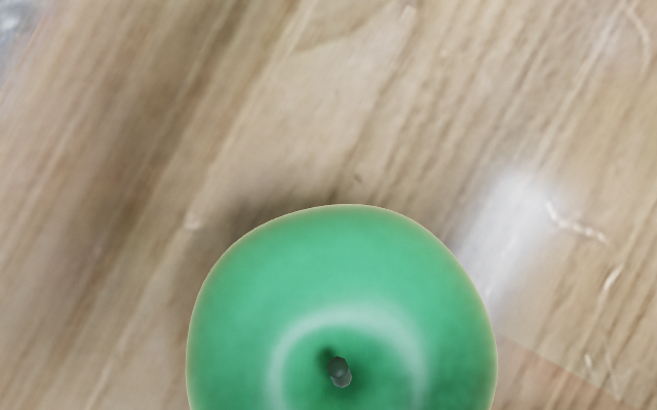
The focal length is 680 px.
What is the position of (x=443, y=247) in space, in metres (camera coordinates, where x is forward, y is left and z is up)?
(0.146, -0.025, -0.009)

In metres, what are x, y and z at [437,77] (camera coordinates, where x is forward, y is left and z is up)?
(0.195, -0.031, 0.037)

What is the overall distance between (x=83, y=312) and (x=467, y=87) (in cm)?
12.8

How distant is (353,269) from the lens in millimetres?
131

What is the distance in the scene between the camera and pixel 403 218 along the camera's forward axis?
0.146 meters

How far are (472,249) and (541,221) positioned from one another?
0.021 meters

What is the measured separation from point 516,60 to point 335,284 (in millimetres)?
101

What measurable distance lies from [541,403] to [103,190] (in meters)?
0.140

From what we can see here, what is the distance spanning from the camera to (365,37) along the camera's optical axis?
0.195 metres

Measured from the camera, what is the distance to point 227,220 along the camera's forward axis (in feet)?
0.641

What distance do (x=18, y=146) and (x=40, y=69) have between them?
0.90 inches

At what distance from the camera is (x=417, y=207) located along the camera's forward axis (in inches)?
7.70

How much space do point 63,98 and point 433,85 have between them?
0.106m

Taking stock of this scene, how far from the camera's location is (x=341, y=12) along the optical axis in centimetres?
19.5

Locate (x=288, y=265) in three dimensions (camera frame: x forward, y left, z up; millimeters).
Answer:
(133, 8, -12)

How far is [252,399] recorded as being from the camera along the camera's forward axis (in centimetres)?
13.0

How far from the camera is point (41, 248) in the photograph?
195 millimetres

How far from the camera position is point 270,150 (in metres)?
0.195
